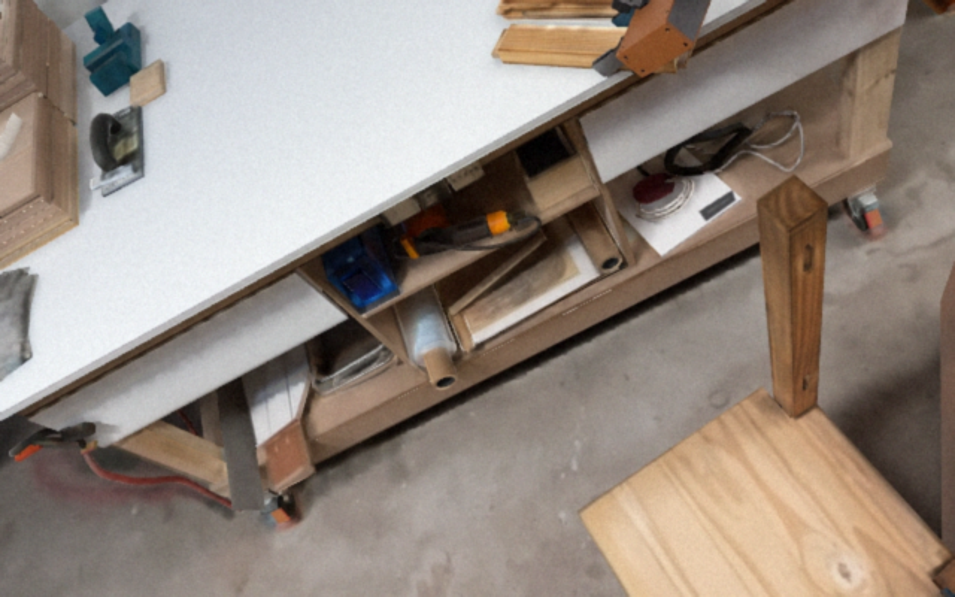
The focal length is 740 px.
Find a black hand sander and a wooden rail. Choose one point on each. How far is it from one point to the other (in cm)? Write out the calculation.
Black hand sander: at (114, 144), depth ≈ 130.6 cm
Wooden rail: at (557, 48), depth ≈ 99.0 cm
Offset across the image ≈ 75.5 cm
Depth offset = 130.6 − 99.0 = 31.6 cm
Total distance = √(offset across the image² + depth offset²) = √(75.5² + 31.6²) = 81.8 cm
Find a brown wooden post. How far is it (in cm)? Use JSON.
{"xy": [794, 235], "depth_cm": 66.0}
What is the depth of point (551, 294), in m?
1.536
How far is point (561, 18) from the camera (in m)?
1.041
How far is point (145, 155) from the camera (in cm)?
126.9
